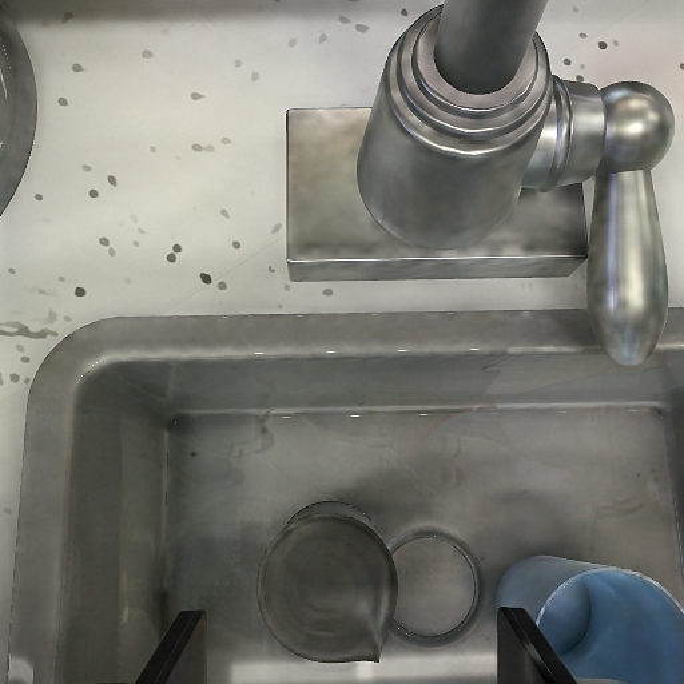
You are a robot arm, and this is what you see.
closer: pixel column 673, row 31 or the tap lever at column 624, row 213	tap lever at column 624, row 213
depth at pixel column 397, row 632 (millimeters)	242
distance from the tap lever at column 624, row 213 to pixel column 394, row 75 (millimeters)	70
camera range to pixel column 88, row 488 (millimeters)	196
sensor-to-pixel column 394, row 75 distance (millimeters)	140
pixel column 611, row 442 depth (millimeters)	257
